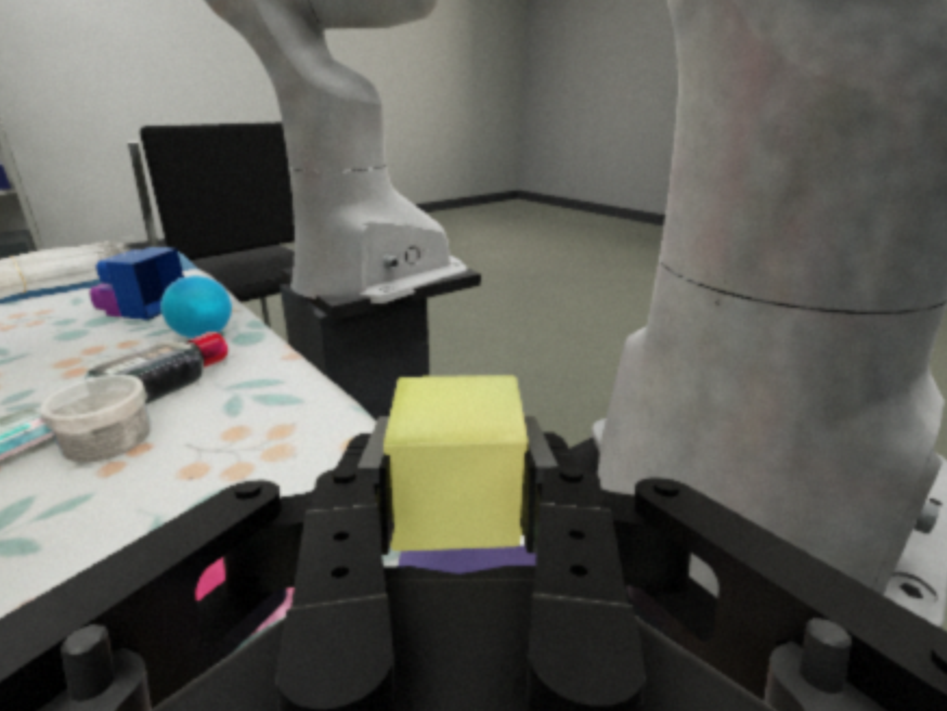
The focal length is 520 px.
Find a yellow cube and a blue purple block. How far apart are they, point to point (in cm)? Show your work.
Yellow cube: at (445, 430), depth ≈ 13.0 cm
Blue purple block: at (133, 295), depth ≈ 55.9 cm
Offset across the image ≈ 35.2 cm
Depth offset = 55.9 - 13.0 = 42.9 cm
Distance = √(offset across the image² + depth offset²) = √(35.2² + 42.9²) = 55.5 cm
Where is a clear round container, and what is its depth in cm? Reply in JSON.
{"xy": [96, 438], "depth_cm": 34.0}
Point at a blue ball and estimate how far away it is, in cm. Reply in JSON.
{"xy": [193, 293], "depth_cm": 49.1}
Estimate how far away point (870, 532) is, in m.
0.21
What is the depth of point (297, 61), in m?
0.52
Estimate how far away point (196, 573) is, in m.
0.09
